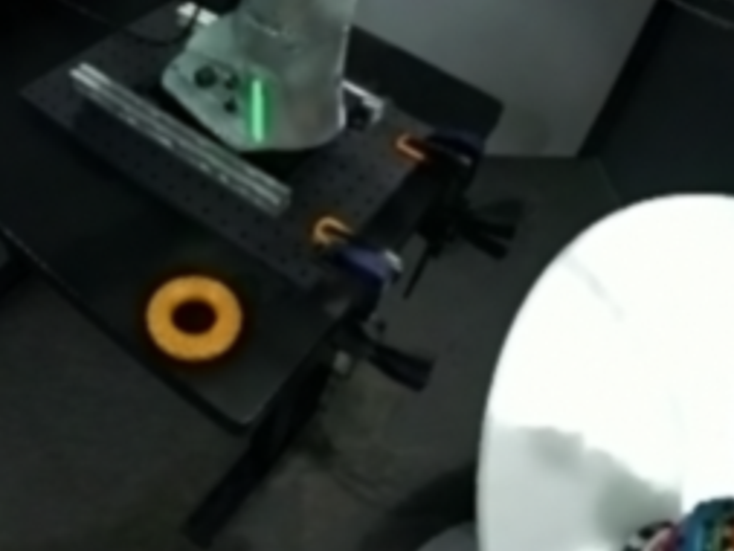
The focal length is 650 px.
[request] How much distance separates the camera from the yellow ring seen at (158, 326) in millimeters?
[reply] 572 millimeters.
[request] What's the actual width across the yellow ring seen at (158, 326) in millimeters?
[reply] 86 millimeters.
